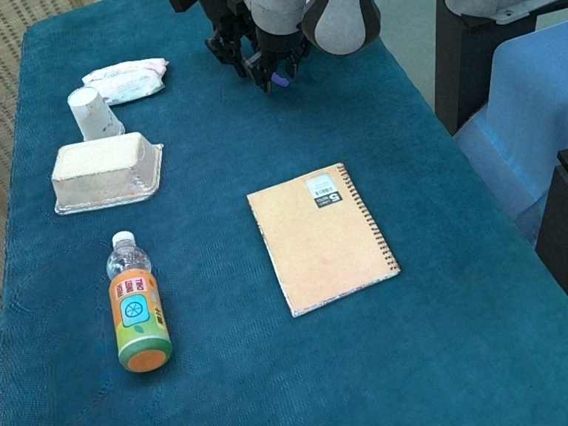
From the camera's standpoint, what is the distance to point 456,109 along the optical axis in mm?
1194

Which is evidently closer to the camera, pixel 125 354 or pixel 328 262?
pixel 125 354

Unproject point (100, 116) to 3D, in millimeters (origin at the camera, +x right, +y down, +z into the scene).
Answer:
(-310, -163, 976)

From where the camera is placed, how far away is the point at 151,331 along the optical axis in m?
0.690

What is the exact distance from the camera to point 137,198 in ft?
3.005

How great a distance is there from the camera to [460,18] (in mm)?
1068

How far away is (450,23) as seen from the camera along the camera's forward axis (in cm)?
110.2

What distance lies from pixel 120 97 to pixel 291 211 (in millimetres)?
457

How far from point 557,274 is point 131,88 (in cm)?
79.8

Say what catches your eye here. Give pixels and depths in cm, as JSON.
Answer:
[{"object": "orange juice bottle", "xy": [154, 345], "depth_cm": 68.1}, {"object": "white tissue pack", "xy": [141, 78], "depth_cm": 107.7}, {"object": "brown spiral notebook", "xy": [325, 251], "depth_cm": 77.5}]

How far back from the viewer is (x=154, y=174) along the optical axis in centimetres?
93.9

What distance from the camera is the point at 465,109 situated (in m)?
1.191

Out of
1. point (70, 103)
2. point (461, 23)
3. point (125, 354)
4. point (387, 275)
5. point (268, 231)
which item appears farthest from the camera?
point (461, 23)

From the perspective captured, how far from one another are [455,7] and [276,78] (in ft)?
1.179

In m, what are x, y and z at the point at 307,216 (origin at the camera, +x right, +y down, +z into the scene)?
(0.033, 0.005, 0.814)

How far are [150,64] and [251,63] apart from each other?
0.278m

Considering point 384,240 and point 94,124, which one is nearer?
point 384,240

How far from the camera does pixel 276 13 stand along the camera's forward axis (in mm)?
813
